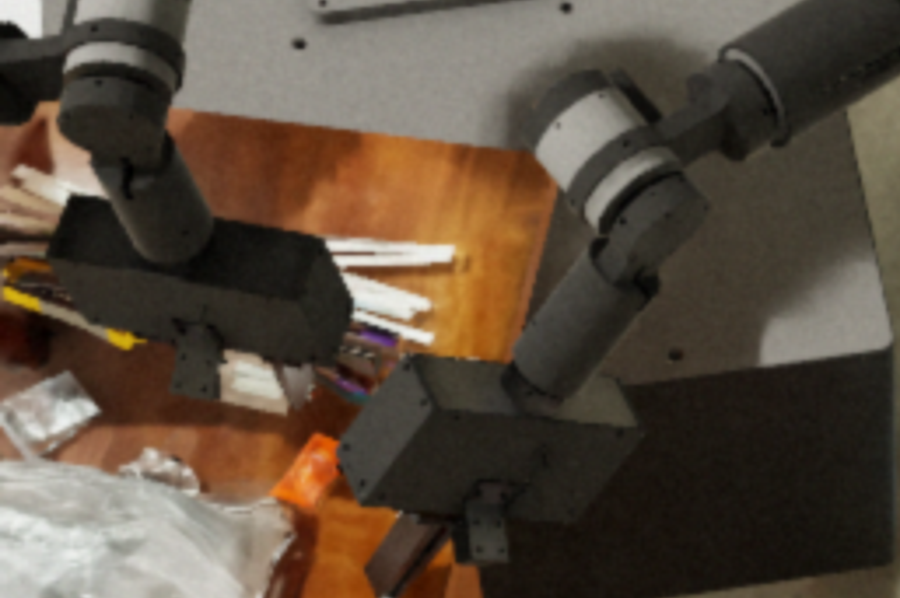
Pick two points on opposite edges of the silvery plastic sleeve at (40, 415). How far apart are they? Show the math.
Actual span ≈ 5.3 cm
Edges: (10, 437), (80, 387)
Span in pixels = √((80 − 10)² + (437 − 387)²) = 86 px
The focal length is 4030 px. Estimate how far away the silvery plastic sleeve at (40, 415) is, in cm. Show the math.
Distance = focal length × actual span ÷ span in pixels = 4030 × 5.3 ÷ 86 = 248.4 cm
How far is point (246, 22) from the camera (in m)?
2.818
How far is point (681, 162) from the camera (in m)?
2.253
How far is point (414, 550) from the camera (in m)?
2.336
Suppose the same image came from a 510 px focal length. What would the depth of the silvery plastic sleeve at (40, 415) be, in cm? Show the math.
Distance = focal length × actual span ÷ span in pixels = 510 × 5.3 ÷ 86 = 31.4 cm
